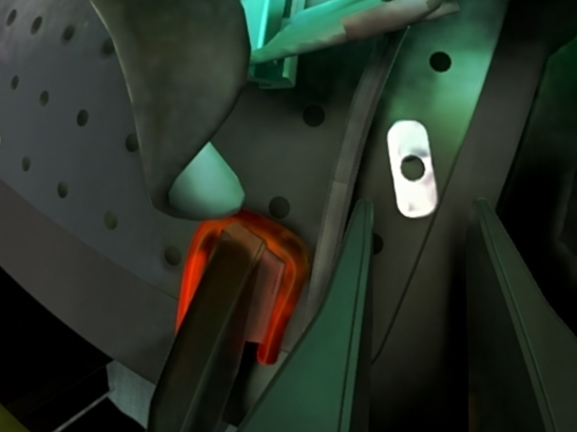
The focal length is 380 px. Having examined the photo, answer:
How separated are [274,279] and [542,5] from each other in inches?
4.49

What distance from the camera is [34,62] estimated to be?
12.1 centimetres

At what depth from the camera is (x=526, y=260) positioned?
0.090 metres

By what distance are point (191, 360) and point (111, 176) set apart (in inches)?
2.44

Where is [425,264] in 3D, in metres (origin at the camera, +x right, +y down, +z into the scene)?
(0.038, 0.014, 0.102)

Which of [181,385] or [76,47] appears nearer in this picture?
[181,385]

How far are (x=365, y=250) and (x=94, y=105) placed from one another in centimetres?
10.1

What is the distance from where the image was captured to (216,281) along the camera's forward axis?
88mm

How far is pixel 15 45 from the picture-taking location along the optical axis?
12.5 centimetres

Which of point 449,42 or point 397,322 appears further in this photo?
point 397,322

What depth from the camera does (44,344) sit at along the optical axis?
875mm

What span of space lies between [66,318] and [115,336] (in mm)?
28

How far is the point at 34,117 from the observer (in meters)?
0.122

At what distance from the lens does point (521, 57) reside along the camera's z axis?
0.090 metres

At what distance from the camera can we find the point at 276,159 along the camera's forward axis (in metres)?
0.098

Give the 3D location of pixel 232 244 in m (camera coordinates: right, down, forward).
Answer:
(-0.013, 0.007, 0.091)

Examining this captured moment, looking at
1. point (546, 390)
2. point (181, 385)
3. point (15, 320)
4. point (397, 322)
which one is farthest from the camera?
point (15, 320)
